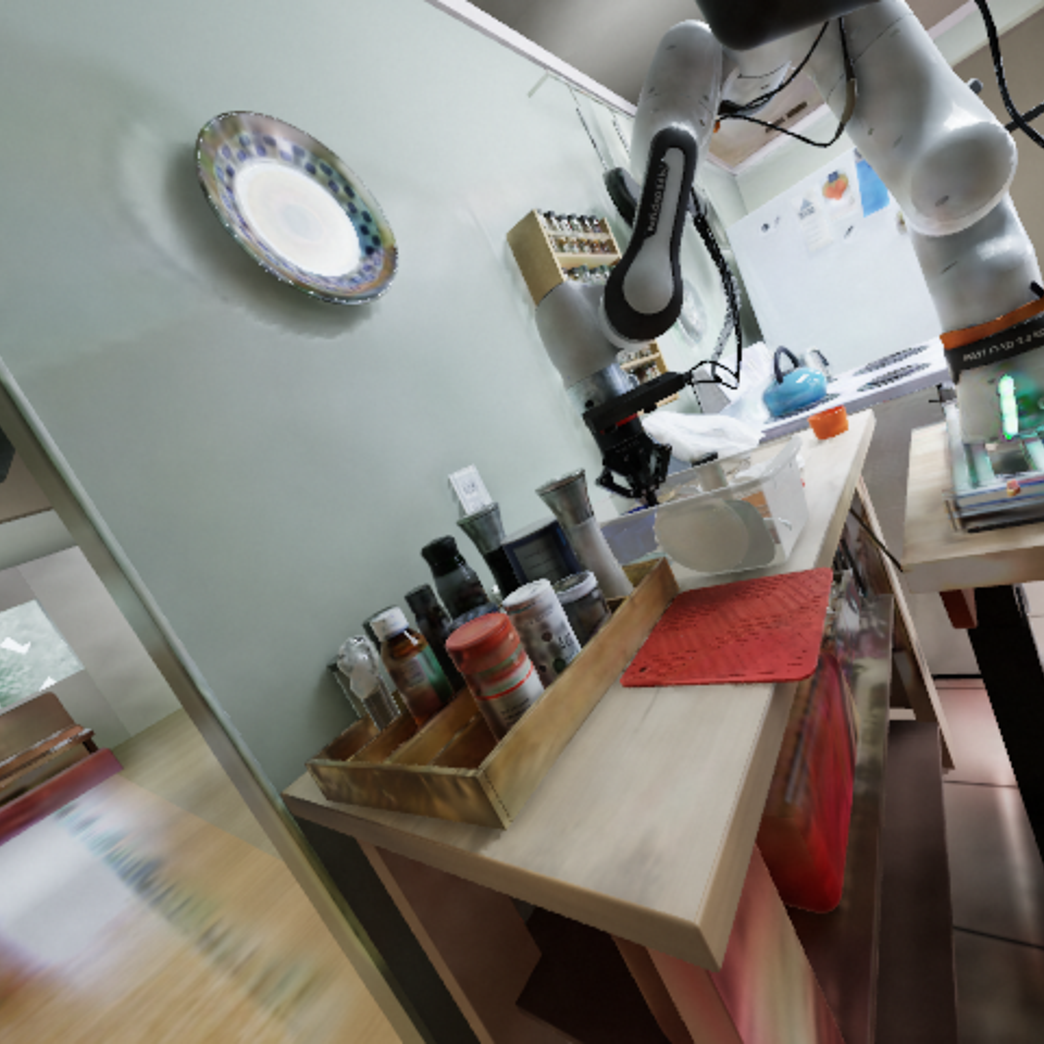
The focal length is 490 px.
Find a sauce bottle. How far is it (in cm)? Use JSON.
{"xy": [405, 653], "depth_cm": 49.2}
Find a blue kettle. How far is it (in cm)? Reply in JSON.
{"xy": [797, 388], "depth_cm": 149.3}
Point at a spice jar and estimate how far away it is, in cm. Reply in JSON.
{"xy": [501, 677], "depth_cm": 40.7}
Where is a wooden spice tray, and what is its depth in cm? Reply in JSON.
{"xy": [414, 771], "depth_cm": 39.9}
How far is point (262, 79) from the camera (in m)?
0.779
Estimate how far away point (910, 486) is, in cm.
76.1
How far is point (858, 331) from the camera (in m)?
2.070
